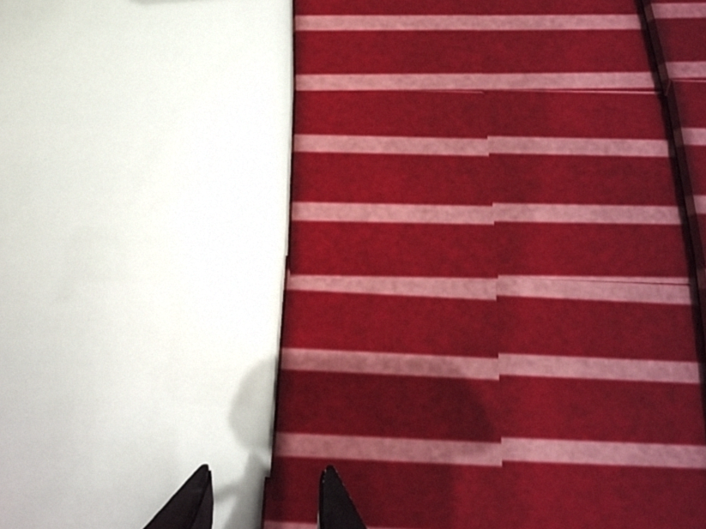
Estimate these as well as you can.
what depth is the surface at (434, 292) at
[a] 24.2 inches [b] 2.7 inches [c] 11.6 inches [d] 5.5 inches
d
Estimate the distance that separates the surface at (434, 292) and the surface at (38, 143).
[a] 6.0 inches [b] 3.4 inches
a
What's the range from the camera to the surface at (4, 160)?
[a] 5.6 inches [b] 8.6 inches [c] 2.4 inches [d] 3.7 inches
a
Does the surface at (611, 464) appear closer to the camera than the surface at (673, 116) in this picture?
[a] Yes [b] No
a
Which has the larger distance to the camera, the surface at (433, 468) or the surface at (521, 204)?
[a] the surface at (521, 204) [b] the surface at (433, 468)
a
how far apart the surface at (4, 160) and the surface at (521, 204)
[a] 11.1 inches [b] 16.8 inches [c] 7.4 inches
c
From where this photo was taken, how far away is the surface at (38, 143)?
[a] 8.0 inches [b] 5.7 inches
b
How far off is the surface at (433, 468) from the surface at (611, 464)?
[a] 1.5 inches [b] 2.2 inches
b
